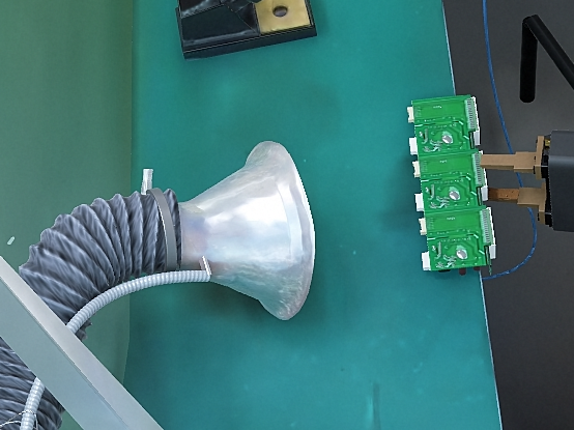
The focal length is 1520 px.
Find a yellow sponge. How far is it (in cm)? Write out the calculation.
Pixel: (294, 0)
Endpoints: (256, 15), (305, 6)
Size in the image = √((305 − 256)² + (15 − 6)²) = 50 px
Actual size ≈ 5.6 cm
Depth = focal length × actual size / size in the image = 1520 × 5.6 / 50 = 170.2 cm
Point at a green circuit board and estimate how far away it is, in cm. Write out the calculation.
Pixel: (472, 234)
Endpoints: (421, 190), (487, 183)
Size in the image = √((487 − 421)² + (190 − 183)²) = 66 px
Actual size ≈ 6.9 cm
Depth = focal length × actual size / size in the image = 1520 × 6.9 / 66 = 158.9 cm
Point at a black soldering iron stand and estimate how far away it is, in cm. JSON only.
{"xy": [211, 9], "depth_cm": 166.2}
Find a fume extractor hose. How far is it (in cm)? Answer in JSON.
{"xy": [156, 231], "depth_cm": 138.4}
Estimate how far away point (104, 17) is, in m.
1.775
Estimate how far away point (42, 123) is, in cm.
169.4
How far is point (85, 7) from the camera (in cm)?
178.4
